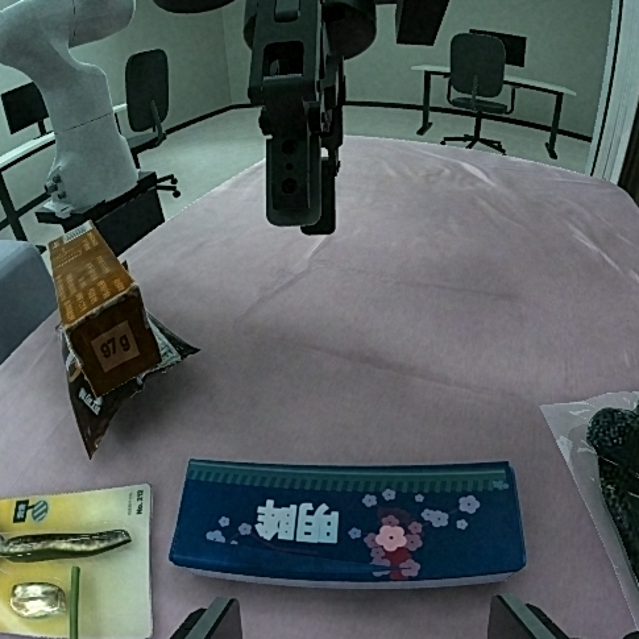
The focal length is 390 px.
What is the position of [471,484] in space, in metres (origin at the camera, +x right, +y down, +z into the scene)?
(0.070, 0.076, 0.163)

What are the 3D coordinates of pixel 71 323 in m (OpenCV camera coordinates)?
(-0.131, -0.001, 0.181)

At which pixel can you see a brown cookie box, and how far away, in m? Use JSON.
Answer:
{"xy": [108, 323], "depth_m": 0.192}

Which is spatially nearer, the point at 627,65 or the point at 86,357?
the point at 86,357

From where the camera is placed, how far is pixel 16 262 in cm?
47.0

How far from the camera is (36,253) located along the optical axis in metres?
0.502

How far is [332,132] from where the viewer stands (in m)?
0.224

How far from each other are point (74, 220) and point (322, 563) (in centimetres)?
65.2

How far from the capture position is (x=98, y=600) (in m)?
0.152

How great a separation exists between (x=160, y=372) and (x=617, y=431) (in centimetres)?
30.0

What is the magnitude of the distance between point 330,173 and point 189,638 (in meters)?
0.247

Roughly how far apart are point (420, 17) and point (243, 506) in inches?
11.22

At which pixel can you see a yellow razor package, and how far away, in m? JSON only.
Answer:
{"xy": [27, 590], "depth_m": 0.143}

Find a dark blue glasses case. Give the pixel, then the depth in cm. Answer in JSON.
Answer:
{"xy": [223, 519], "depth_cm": 16.1}

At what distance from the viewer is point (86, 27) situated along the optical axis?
0.426 metres

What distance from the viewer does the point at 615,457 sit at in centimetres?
18.2

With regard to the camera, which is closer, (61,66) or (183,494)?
(183,494)

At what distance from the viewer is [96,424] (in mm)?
217

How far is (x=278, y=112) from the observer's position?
0.444 ft
